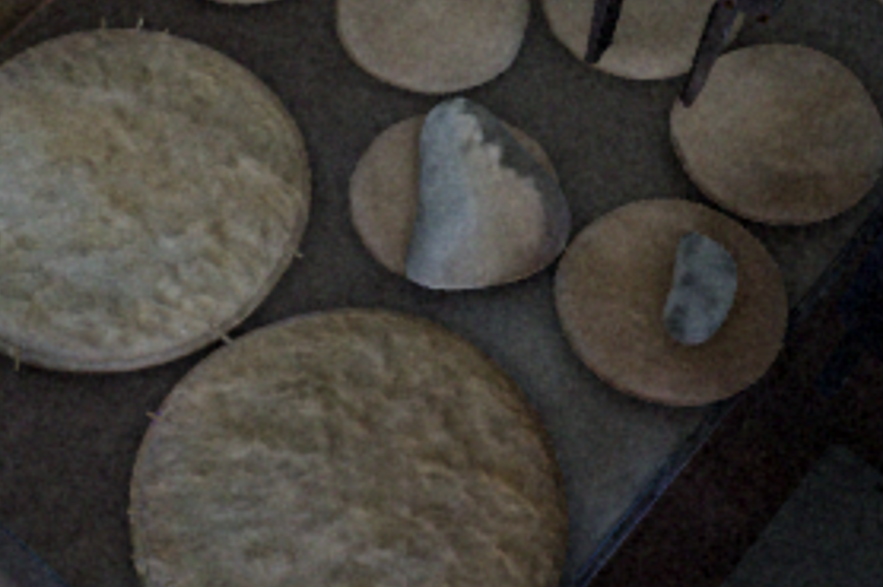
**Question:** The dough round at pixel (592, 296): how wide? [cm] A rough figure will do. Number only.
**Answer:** 16

